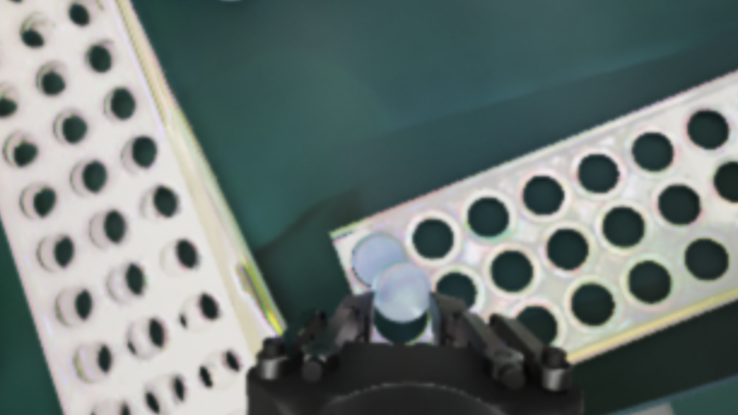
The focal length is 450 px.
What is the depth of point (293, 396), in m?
0.115
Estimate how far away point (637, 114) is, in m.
0.270
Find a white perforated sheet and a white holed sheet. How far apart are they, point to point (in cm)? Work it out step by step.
White perforated sheet: at (78, 396), depth: about 26.4 cm
White holed sheet: at (471, 256), depth: about 26.5 cm
Gap in the image plane: about 24.6 cm
Depth gap = 26.5 - 26.4 = 0.1 cm
Straight-line distance = sqrt(gap in the image plane^2 + depth gap^2) = sqrt(24.6^2 + 0.1^2) = 24.6 cm
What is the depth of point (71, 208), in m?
0.278
